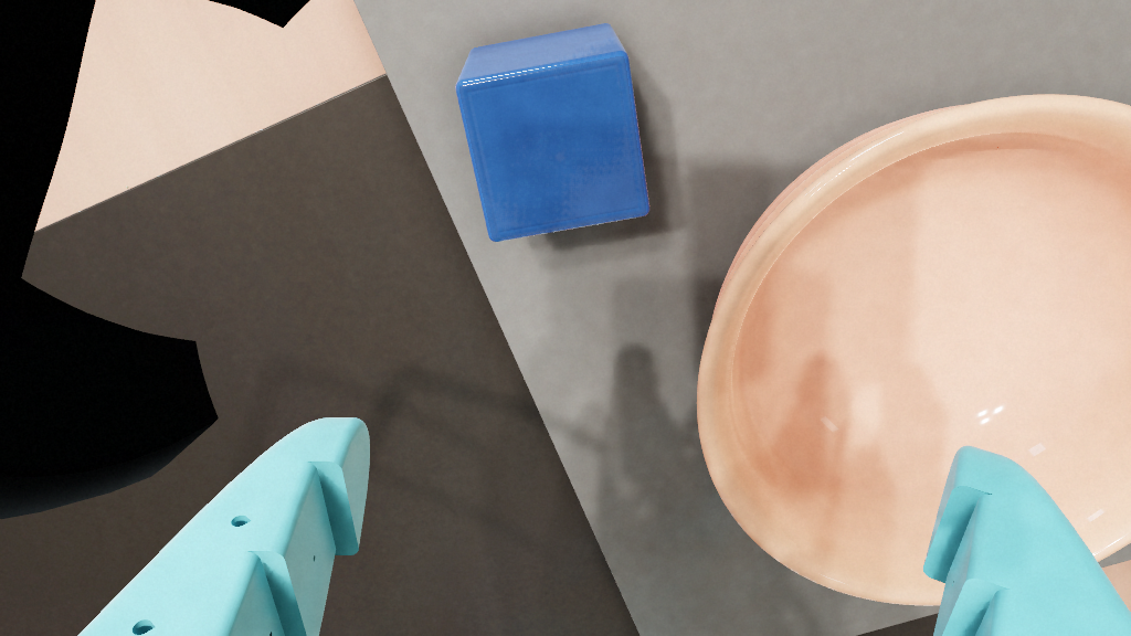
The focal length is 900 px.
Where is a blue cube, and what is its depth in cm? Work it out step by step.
Location: (581, 140)
Edges: (469, 148), (637, 117)
Span in the image = √((637 - 469)² + (148 - 117)²) = 171 px
Physical span ≈ 2.8 cm
Distance from the camera = focal length · physical span / span in the image = 900 · 2.8 / 171 = 14.7 cm
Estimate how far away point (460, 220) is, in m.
0.194
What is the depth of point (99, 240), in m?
0.197
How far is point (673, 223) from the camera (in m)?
0.195
